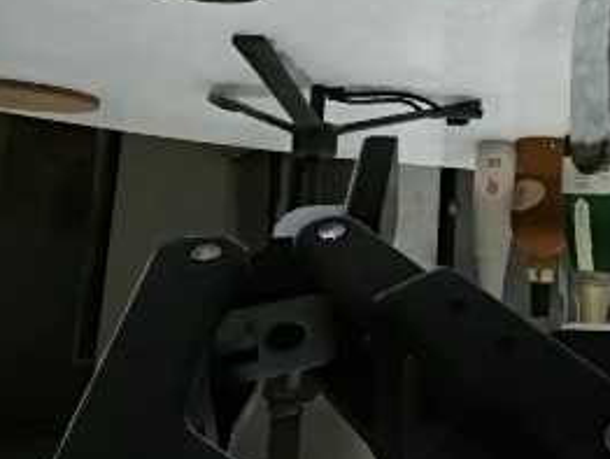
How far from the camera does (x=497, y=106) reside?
77.6 centimetres

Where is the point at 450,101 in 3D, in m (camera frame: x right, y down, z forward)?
(0.159, -0.141, 0.770)

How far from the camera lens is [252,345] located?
0.385ft

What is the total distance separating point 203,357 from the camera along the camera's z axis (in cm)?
9.9

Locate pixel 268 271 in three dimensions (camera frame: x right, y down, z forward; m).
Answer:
(-0.005, 0.006, 0.119)

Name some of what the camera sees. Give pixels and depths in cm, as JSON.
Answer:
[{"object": "black tripod", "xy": [310, 138], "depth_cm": 70.7}]

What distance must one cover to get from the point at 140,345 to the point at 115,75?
2.367 ft

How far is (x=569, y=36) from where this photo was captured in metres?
0.478

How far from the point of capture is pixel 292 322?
0.116 m

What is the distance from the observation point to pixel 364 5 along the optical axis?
0.458m

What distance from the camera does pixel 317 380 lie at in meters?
0.123

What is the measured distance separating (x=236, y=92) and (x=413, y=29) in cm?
35.0

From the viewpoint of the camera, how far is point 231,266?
0.366 ft
